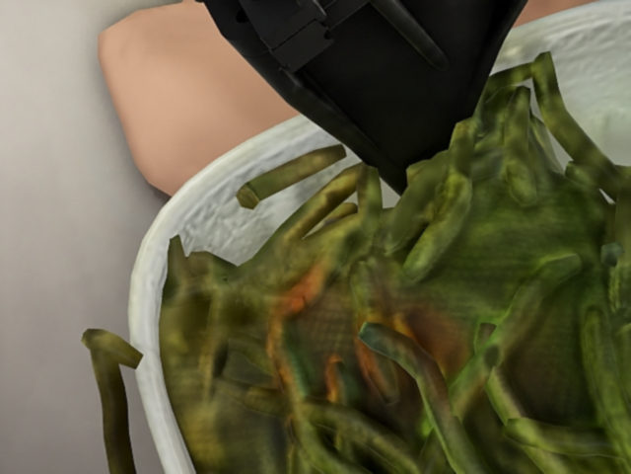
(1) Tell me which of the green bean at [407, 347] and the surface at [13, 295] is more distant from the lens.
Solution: the surface at [13, 295]
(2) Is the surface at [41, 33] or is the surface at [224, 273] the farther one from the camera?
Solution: the surface at [41, 33]
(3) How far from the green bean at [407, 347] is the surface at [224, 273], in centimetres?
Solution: 4.3 centimeters
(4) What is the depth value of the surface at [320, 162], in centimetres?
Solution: 39.1 centimeters
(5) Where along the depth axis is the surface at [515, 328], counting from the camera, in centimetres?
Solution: 36.1 centimeters
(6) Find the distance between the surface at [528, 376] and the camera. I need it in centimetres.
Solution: 36.3 centimeters
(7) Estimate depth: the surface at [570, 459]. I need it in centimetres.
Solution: 35.6 centimeters
